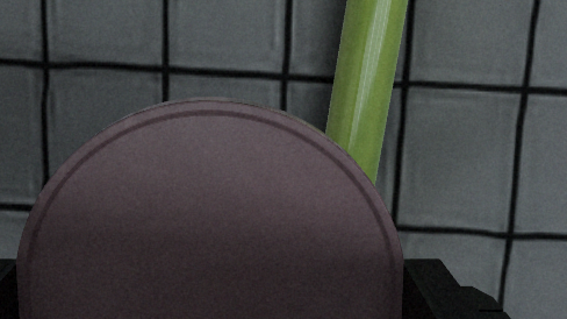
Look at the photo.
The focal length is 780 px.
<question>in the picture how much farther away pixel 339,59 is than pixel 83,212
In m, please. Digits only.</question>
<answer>0.106</answer>
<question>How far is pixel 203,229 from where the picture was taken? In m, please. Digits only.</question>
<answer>0.128</answer>
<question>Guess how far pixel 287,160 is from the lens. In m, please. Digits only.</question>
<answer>0.126</answer>
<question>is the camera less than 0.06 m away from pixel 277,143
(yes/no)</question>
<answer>no</answer>
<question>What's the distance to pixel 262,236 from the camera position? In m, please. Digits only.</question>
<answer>0.129</answer>
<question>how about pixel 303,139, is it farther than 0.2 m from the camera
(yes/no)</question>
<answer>no</answer>
